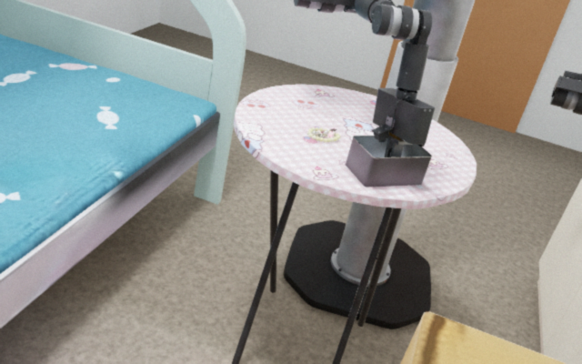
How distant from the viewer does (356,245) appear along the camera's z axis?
6.656 feet

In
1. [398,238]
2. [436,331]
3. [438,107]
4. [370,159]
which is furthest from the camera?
[398,238]

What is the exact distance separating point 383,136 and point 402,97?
8.5cm

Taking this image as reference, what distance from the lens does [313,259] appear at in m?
2.141

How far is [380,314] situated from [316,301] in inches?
8.31

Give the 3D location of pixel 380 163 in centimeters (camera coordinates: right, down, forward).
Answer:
(17.8, -3.7, 122.0)

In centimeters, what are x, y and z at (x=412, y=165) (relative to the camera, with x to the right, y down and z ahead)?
(24.9, -3.4, 125.6)

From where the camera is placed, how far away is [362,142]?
1.298 m

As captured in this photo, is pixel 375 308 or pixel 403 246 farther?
pixel 403 246

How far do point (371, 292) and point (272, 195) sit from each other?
43.7 cm

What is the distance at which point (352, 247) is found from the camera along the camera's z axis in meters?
2.044

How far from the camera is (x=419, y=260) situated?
2267mm

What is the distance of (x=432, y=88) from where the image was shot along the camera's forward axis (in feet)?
5.718

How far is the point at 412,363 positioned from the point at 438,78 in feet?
3.981

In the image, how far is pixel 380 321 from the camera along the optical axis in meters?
1.934

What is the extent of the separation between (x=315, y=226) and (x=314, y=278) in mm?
317

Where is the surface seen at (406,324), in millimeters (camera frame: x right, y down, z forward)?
(369, 457, 1968)

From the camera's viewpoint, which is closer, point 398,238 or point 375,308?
point 375,308

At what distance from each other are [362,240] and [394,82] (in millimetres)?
537

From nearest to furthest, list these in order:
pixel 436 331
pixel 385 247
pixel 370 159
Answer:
1. pixel 436 331
2. pixel 370 159
3. pixel 385 247

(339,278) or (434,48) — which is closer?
(434,48)

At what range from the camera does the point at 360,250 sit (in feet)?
6.656

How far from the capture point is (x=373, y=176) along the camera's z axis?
4.038ft
